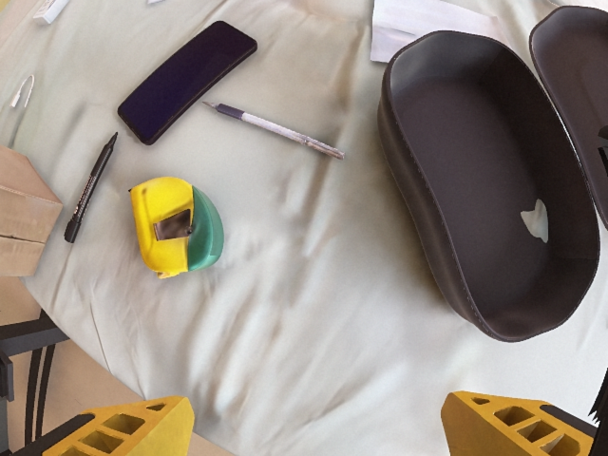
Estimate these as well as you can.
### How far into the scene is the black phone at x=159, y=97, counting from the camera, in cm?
About 26.4 centimetres from the camera.

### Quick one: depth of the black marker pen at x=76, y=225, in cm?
It's 24.7 centimetres away.

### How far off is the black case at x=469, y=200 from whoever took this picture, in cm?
Roughly 25.7 centimetres.

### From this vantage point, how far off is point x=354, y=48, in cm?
Close to 28.2 centimetres.

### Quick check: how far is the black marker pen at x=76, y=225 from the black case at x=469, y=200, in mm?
About 422 millimetres apart.

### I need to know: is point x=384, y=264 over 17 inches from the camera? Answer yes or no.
no

